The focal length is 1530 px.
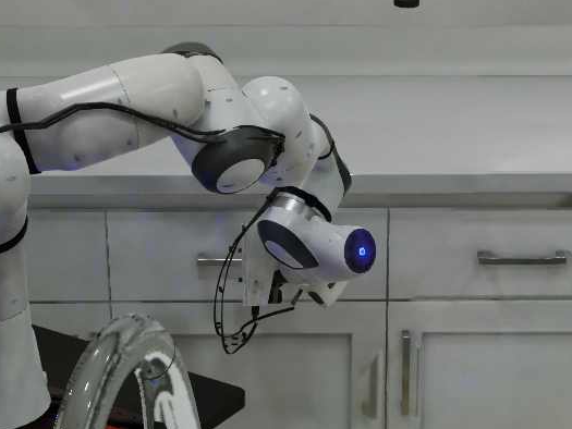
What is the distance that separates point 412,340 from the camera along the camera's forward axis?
2.69 metres

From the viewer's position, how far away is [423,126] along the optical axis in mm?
2824

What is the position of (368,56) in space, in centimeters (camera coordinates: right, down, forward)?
(17.1, -32.7, 315.1)

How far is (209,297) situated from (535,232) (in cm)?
57.6

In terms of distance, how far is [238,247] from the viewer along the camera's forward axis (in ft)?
8.65

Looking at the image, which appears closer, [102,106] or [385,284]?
[102,106]

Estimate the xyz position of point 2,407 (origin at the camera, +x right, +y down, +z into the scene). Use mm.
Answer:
(-347, 237, 1894)

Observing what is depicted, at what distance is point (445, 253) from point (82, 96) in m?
0.98

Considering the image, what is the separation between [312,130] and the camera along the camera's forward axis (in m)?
2.10

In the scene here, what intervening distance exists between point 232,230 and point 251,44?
64.2cm

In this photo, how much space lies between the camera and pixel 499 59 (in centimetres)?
315.0

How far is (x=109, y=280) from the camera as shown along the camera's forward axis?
2.68 metres

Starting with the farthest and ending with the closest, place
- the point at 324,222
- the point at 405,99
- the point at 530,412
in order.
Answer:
the point at 405,99, the point at 530,412, the point at 324,222

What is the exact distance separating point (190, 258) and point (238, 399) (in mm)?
600

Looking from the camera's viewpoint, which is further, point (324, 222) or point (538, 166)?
point (538, 166)

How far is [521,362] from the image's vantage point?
8.908 ft

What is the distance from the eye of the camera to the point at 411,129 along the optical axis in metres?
2.81
